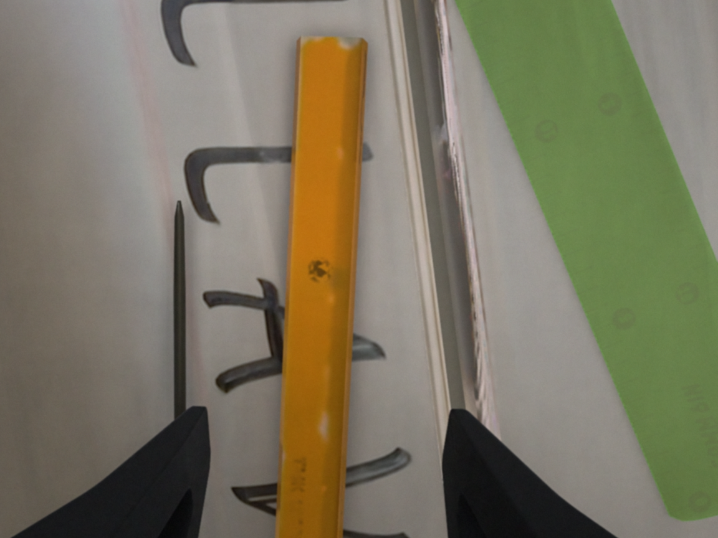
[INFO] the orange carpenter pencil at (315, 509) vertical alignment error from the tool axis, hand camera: down: 0.04 m
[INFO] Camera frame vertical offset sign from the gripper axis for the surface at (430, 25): up
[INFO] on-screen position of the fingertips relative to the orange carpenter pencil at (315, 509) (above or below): above
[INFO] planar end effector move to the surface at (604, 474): right: 0.07 m, then down: 0.04 m
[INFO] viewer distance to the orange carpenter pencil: 0.15 m
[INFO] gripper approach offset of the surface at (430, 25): 0.08 m
